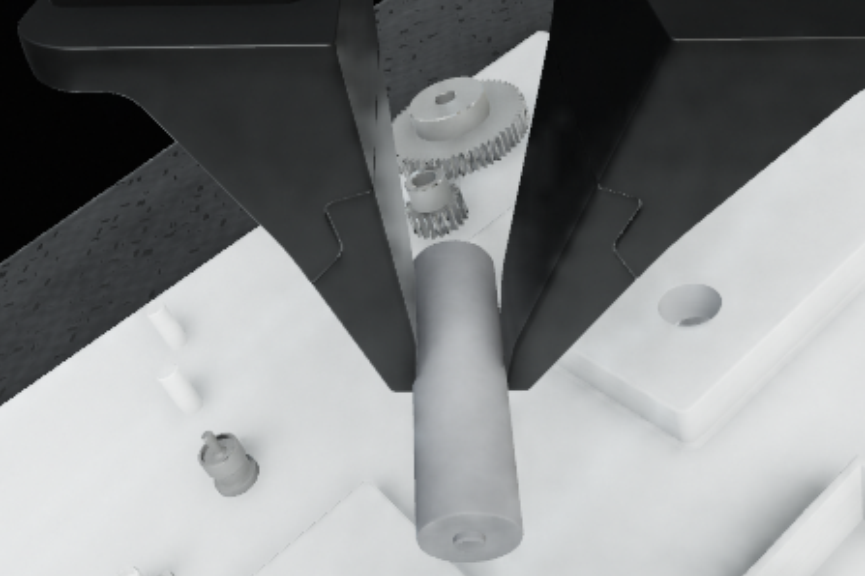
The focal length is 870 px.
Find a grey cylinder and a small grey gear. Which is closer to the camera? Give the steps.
Grey cylinder: pixel (465, 331), depth ≈ 13.2 cm
Small grey gear: pixel (426, 203), depth ≈ 32.1 cm
Comparison: 13.2 < 32.1
Closer to the camera: grey cylinder
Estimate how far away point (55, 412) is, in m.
0.33
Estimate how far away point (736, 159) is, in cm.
8.7
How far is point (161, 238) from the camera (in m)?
0.41
